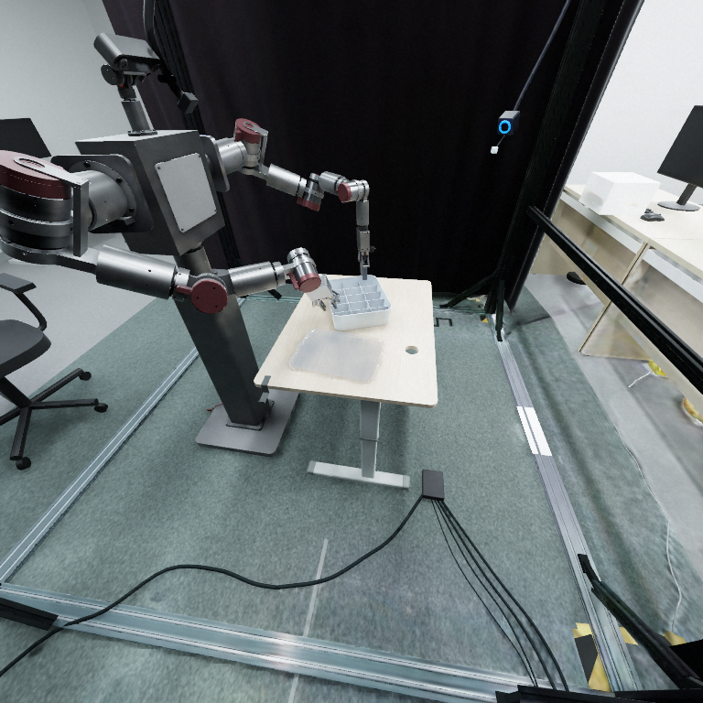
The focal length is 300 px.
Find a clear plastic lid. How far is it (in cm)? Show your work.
Position in the image: (348, 361)
Endpoints: (295, 347), (382, 362)
Apparent size = √((382 - 295)² + (362 - 347)²) = 88 px
True size ≈ 32.2 cm
Distance from the camera = focal length · true size / apparent size = 300 · 32.2 / 88 = 109.8 cm
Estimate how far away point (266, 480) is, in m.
1.34
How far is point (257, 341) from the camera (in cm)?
211.1
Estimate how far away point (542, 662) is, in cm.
88.6
